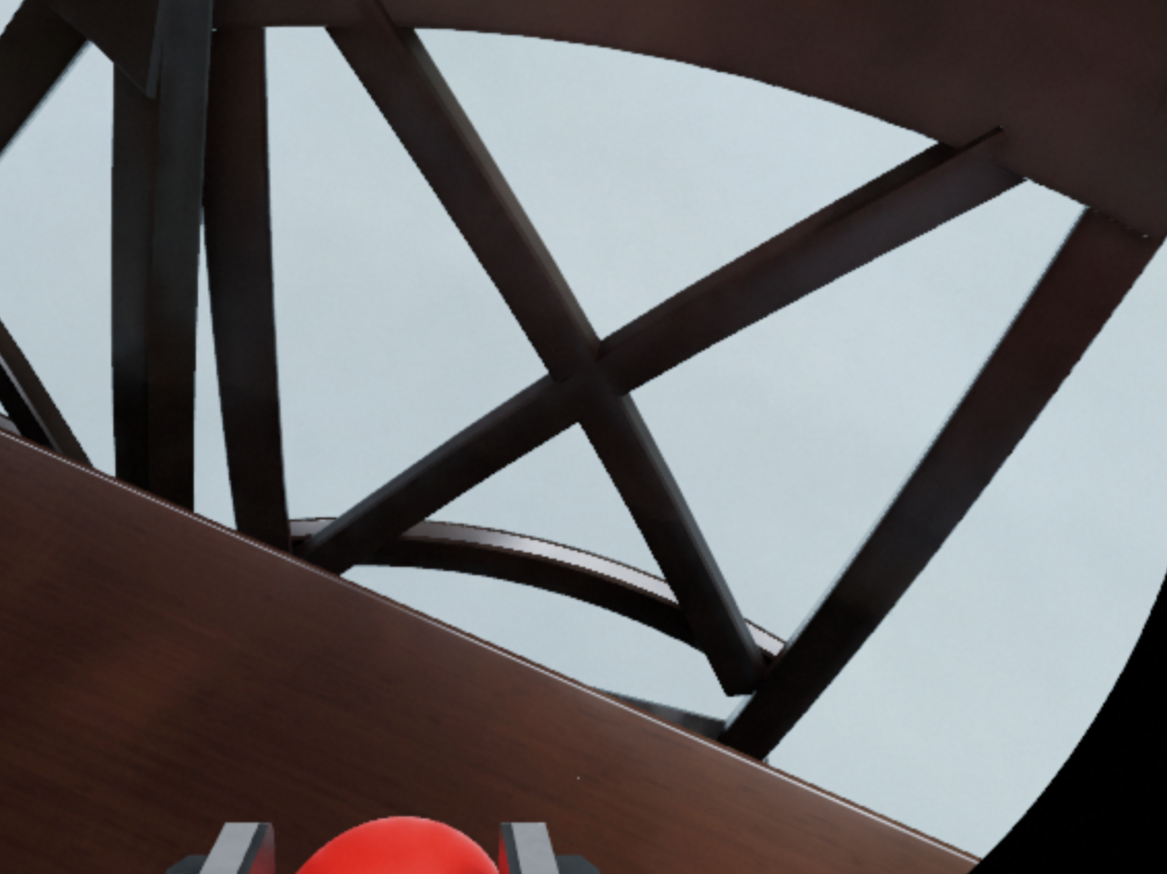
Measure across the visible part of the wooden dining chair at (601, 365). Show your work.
True size ≈ 38.2 cm
Edges: (217, 365), (1075, 365)
Size in pixels = 1075 - 217 = 858 px
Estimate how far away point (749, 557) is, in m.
1.31
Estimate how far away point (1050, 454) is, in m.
1.43
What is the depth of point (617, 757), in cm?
35.5
